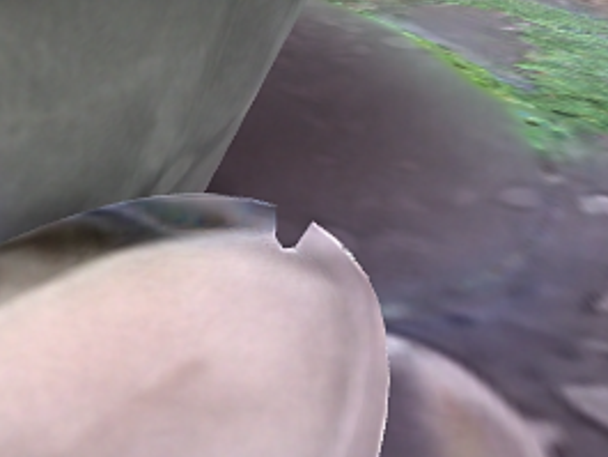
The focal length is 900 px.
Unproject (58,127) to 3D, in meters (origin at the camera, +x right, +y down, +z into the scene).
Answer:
(-0.054, -0.022, 0.194)

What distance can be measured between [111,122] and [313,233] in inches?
2.09

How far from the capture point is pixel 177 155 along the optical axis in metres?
0.238

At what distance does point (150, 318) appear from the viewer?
180mm

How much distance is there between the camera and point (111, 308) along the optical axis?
7.02 inches

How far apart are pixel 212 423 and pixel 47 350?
33 mm

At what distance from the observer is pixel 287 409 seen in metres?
0.168

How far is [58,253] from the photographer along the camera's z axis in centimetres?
18.2

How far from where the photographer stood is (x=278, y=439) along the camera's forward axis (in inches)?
6.33

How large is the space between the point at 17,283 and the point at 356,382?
0.223 ft

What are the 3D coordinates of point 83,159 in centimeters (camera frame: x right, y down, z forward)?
(-5.2, -1.6, 20.8)

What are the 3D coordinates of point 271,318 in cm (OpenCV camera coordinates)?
(-0.7, 1.9, 19.1)

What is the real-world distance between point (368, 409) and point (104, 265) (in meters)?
0.063

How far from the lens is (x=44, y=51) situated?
0.576ft

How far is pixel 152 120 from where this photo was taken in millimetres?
214

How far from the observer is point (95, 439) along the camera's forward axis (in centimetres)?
15.1
